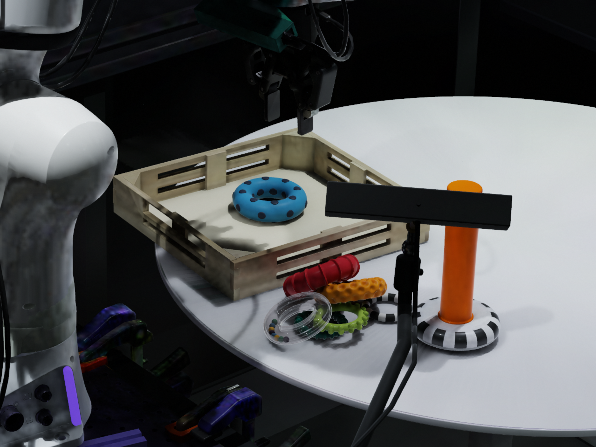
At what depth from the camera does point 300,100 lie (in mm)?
2686

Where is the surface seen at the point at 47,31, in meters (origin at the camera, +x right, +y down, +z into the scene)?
(-0.243, -0.186, 2.132)

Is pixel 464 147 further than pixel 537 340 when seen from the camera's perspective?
Yes

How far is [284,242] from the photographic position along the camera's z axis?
2.778 metres

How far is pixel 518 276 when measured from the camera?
2.722 meters

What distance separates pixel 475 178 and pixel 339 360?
1.738 ft

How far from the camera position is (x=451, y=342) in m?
2.534

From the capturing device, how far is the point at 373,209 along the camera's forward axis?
6.792 feet

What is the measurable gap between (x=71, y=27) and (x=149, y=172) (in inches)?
27.59

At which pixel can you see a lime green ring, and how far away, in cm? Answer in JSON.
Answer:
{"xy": [356, 310], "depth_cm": 258.5}

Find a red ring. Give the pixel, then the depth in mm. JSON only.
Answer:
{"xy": [346, 269], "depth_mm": 2596}

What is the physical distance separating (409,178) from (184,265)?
0.396 metres

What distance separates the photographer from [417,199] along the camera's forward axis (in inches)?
81.54

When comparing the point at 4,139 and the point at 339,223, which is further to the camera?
the point at 339,223

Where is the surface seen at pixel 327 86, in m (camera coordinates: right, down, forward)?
(0.036, -0.166, 2.664)

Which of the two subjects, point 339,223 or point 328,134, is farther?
point 328,134

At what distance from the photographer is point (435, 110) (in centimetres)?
316.7

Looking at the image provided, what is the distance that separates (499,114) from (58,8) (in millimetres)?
1159

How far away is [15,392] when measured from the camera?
7.451 ft

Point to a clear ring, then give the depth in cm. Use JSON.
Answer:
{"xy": [293, 307], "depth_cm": 258.0}
